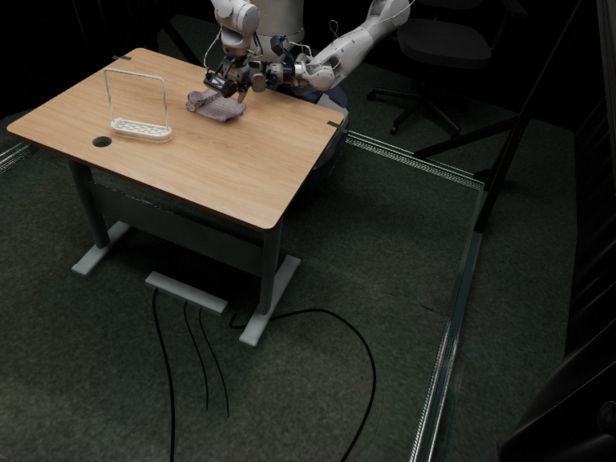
Operator: What's the distance from my viewpoint to the spot at [441, 352]?
Robot: about 1.57 m
Operator: Which one is closer to the lens, the spot at [161, 153] or the spot at [221, 398], in this image?
Robot: the spot at [161, 153]
Operator: How far into the scene is the white towel rack near [128, 128], counting from the camera?
Robot: about 1.25 m
Operator: How much depth separates the spot at [270, 371] from the spot at [438, 242]?
Robot: about 0.52 m
